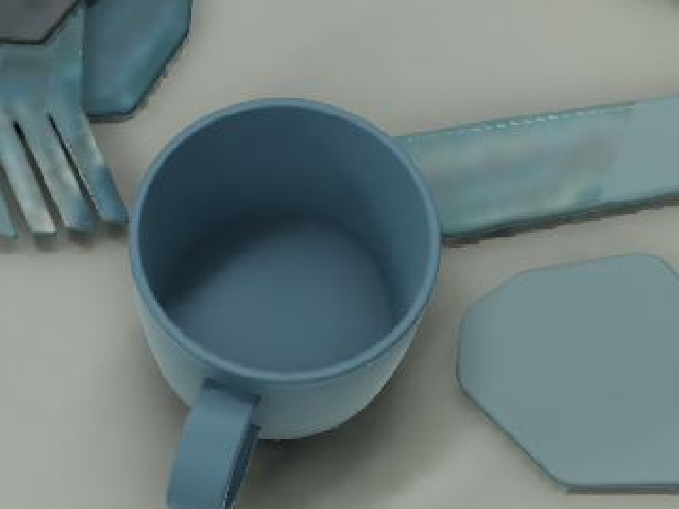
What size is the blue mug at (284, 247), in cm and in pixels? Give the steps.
Actual span ≈ 6.3 cm
Edges: (263, 98), (312, 435)
Apparent span = √((312 - 263)² + (435 - 98)²) = 341 px
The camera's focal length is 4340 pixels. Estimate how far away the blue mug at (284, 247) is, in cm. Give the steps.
Distance = focal length · actual span / apparent span = 4340 · 6.3 / 341 = 80.2 cm
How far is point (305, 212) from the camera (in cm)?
83.0
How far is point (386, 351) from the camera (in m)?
0.78
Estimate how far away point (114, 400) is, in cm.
81.7
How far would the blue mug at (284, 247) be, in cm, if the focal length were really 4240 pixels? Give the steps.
Distance = focal length · actual span / apparent span = 4240 · 6.3 / 341 = 78.3 cm
